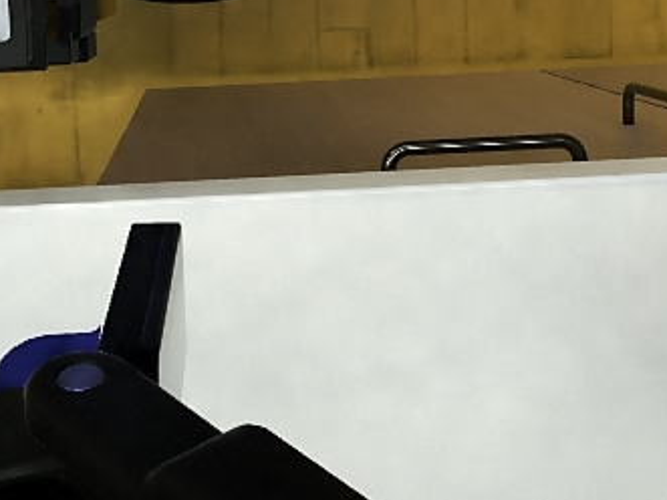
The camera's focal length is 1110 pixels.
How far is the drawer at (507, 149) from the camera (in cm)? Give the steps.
True size ≈ 10.4 cm
Endpoints: (385, 156), (583, 146)
Size in the image = √((583 - 385)² + (156 - 146)²) = 198 px
Depth = focal length × true size / size in the image = 1110 × 10.4 / 198 = 58.3 cm
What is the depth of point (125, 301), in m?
0.13
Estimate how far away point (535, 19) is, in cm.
132.5
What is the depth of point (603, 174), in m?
0.47
